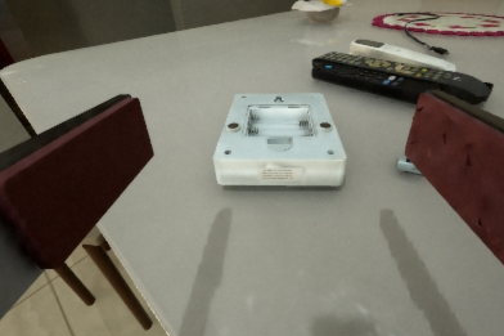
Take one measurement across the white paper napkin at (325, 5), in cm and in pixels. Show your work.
Physical size ≈ 16.1 cm
Opposite edges: (293, 5), (345, 5)
Apparent size = 345 - 293 = 52 px
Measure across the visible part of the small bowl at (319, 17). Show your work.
Physical size ≈ 8.2 cm
Opposite edges: (308, 18), (337, 14)
Apparent size = sqrt((337 - 308)^2 + (18 - 14)^2) = 29 px
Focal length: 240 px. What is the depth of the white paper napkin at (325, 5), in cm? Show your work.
Depth = focal length * physical size / apparent size = 240 * 16.1 / 52 = 74.3 cm
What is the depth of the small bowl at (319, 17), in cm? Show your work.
Depth = focal length * physical size / apparent size = 240 * 8.2 / 29 = 67.9 cm
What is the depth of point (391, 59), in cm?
33.2
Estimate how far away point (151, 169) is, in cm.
18.3
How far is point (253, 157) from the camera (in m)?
0.146
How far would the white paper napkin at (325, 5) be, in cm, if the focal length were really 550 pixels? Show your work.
Depth = focal length * physical size / apparent size = 550 * 16.1 / 52 = 170.3 cm
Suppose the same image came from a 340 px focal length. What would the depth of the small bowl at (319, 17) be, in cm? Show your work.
Depth = focal length * physical size / apparent size = 340 * 8.2 / 29 = 96.1 cm
